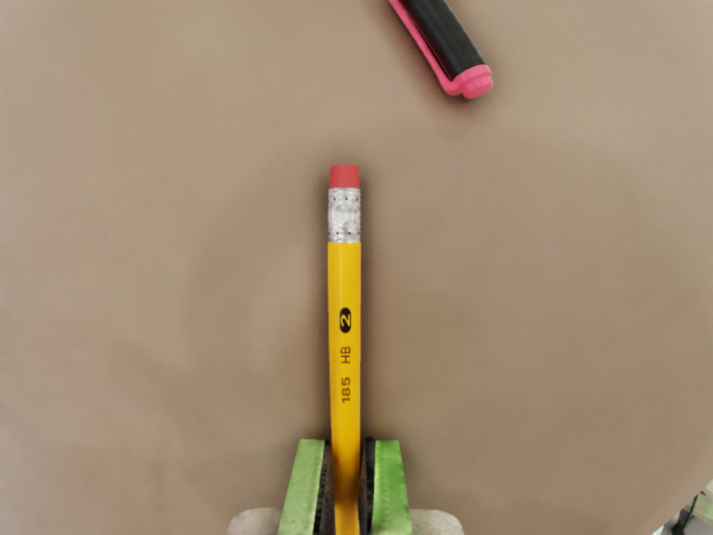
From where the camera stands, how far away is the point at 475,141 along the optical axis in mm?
79

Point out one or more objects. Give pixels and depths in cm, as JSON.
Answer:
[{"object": "yellow pencil", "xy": [344, 279], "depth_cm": 7.4}]

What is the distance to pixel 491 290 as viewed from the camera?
8.2 cm

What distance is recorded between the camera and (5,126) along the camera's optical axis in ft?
0.25

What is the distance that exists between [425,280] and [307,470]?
5.4 cm

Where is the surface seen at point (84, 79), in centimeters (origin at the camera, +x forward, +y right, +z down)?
(7.5, -9.0, -6.2)

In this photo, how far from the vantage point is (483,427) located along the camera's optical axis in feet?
0.28

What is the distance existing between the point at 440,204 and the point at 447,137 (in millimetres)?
17

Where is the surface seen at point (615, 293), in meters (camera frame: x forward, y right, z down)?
(0.083, 0.078, 0.008)

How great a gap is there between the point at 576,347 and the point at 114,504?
18.0 cm

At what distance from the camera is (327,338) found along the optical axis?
0.08 metres

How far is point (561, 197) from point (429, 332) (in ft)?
0.17

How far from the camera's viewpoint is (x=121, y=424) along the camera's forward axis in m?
0.09

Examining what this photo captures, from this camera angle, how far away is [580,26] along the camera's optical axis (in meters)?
0.07

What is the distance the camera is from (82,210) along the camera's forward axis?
80 mm
